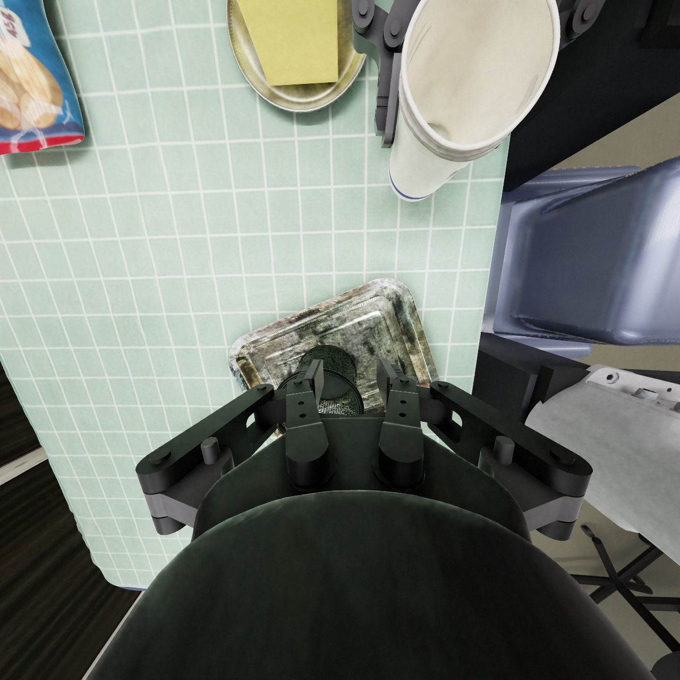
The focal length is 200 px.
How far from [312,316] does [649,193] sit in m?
0.391

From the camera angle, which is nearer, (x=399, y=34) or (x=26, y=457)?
(x=399, y=34)

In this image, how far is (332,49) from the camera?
181mm

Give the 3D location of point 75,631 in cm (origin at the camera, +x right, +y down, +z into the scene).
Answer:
(-67.2, 74.1, 51.9)

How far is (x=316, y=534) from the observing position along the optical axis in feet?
0.072

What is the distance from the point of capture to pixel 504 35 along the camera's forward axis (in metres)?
0.109

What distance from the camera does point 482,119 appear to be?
0.140 metres

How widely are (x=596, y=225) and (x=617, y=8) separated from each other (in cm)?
20.5

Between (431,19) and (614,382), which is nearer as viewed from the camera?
(431,19)

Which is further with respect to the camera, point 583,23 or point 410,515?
point 583,23

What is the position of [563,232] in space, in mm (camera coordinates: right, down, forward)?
(335, -161, 306)

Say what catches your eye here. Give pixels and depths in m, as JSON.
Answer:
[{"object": "paper cup", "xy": [477, 39], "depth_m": 0.116}]

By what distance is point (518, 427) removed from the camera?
0.073 m

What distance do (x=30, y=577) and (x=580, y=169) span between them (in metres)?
1.686

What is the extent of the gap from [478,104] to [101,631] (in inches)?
49.94

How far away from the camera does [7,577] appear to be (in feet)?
1.559

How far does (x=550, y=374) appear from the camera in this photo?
10.59 inches

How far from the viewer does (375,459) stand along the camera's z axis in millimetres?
61
